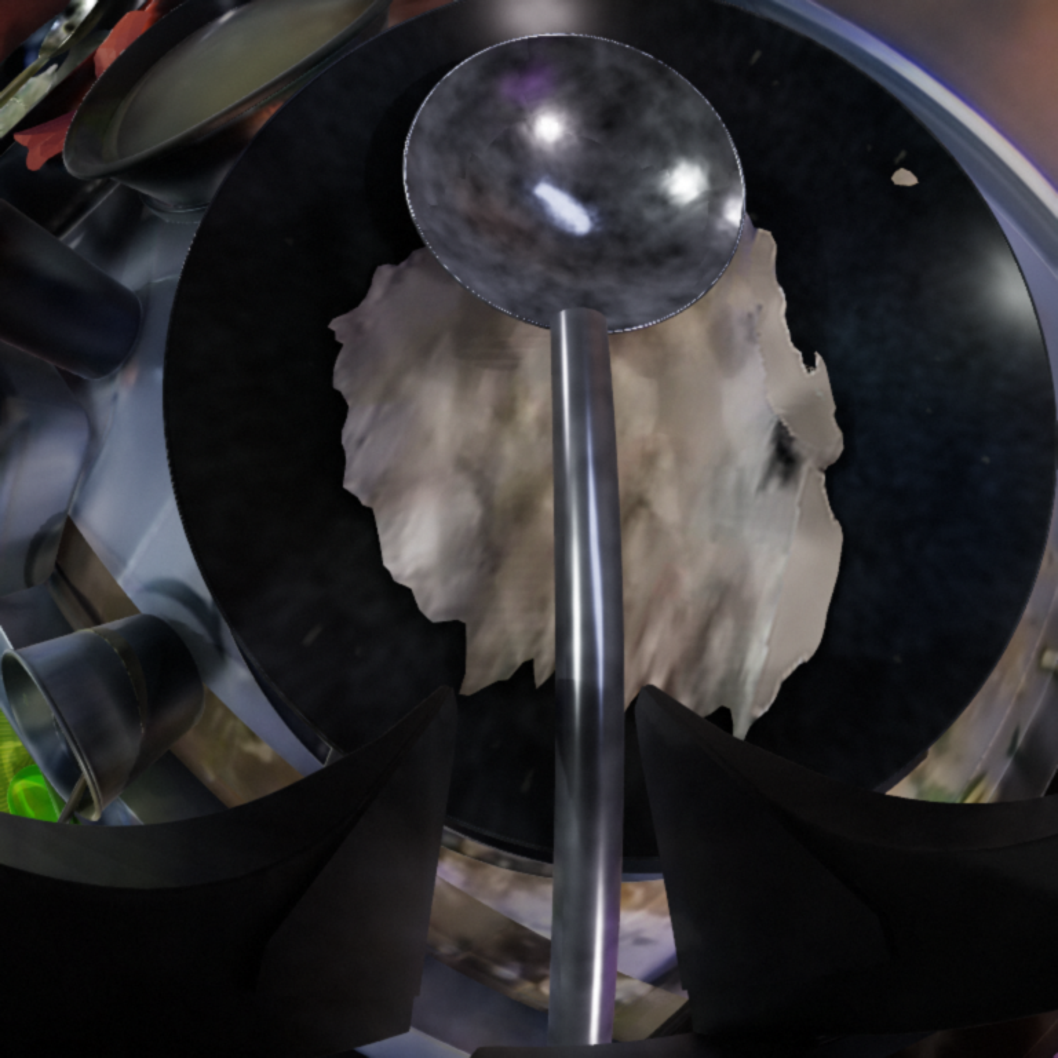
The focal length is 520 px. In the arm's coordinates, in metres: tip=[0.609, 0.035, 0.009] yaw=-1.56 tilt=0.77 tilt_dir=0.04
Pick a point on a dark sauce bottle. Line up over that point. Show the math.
Dark sauce bottle: at (36, 266)
Spot straight below the gripper: (545, 651)
Gap right in the picture: about -0.277 m
Gap up in the picture: about 0.190 m
Picture right, in the arm's axes = (cos(yaw), sin(yaw)) = (cos(-1.56), sin(-1.56)) = (0.011, -1.000)
Picture up, in the arm's axes = (-sin(yaw), cos(yaw)) = (1.000, 0.011)
Move = gap right * picture right + gap up * picture up = -0.277 * (0.011, -1.000) + 0.190 * (1.000, 0.011) = (0.187, 0.279) m
New position = tip + move = (0.609, 0.035) + (0.187, 0.279) = (0.796, 0.314) m
Length of the move = sqrt(0.187^2 + 0.279^2) = 0.336 m
Already lined up (within 0.02 m)? 0.336 >= 0.02, so no
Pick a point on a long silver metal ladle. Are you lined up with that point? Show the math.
Long silver metal ladle: at (542, 193)
Spot straight below the gripper: (545, 651)
Gap right in the picture: about 0.000 m
Gap up in the picture: about 0.183 m
Picture right, in the arm's axes = (cos(yaw), sin(yaw)) = (cos(-1.56), sin(-1.56)) = (0.011, -1.000)
Picture up, in the arm's axes = (-sin(yaw), cos(yaw)) = (1.000, 0.011)
Move = gap right * picture right + gap up * picture up = 0.000 * (0.011, -1.000) + 0.183 * (1.000, 0.011) = (0.183, 0.002) m
New position = tip + move = (0.609, 0.035) + (0.183, 0.002) = (0.792, 0.037) m
Length of the move = sqrt(0.183^2 + 0.002^2) = 0.183 m
Lined up (within 0.02 m)? 0.183 >= 0.02, so no
